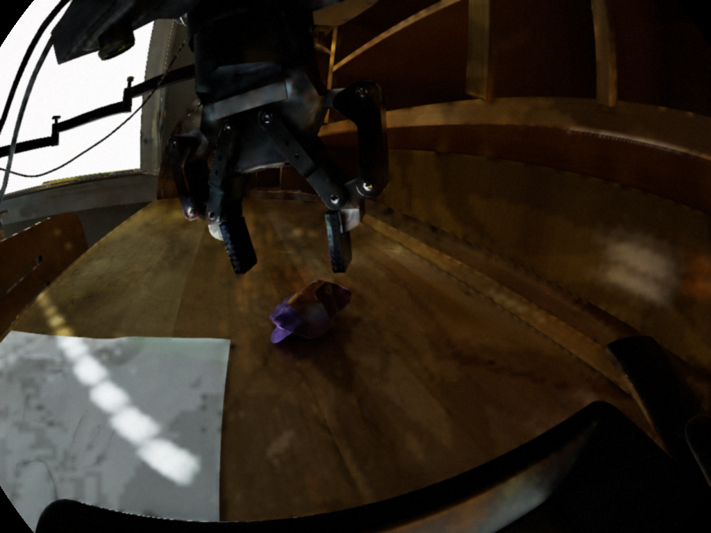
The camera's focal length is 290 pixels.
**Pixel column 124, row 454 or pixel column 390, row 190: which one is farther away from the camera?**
That's pixel column 390, row 190.

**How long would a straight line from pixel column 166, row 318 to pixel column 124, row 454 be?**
It's about 12.1 cm.

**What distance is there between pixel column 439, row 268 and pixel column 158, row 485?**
They're about 32.2 cm apart.

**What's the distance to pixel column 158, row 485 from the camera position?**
Close to 7.0 cm.

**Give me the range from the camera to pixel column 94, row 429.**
8.0 cm from the camera.

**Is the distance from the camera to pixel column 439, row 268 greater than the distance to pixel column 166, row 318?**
yep

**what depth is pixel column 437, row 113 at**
Roughly 16.6 cm from the viewpoint.

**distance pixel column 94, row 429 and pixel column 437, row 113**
It's about 26.6 cm.

